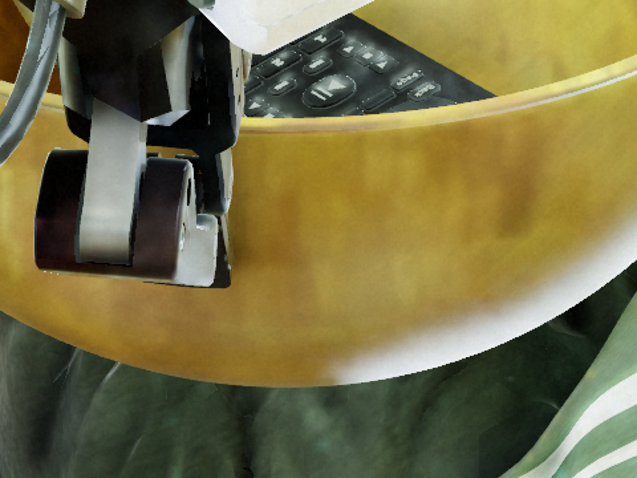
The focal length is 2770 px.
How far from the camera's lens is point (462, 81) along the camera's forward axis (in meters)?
0.76

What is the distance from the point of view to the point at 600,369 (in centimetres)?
92.9

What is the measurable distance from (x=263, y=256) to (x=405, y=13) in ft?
0.75

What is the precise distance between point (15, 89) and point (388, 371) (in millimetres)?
253

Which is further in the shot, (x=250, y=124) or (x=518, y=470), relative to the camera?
(x=518, y=470)

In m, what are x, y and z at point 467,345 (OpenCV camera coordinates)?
(0.036, 0.026, 0.672)

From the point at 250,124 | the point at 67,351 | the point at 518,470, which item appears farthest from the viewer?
the point at 67,351

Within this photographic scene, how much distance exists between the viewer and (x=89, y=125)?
1.815ft

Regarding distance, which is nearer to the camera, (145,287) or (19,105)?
(19,105)

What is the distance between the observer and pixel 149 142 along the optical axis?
55.6 centimetres

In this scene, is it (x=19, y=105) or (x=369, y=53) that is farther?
(x=369, y=53)

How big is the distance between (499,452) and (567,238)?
1.017 feet

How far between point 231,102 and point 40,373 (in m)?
0.47

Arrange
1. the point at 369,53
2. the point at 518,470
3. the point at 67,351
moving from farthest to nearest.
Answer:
the point at 67,351
the point at 518,470
the point at 369,53

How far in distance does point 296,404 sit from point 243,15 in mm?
531

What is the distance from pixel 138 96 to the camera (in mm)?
506

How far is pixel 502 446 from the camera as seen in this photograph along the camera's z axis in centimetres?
94.1

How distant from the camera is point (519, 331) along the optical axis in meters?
0.68

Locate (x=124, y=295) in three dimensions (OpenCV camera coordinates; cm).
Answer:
(-4.5, 1.3, 63.5)

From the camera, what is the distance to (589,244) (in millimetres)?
649

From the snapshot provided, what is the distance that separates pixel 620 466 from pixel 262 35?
1.645ft

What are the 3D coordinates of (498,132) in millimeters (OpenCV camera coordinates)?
(39, -23, 605)

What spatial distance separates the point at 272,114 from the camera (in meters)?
0.77
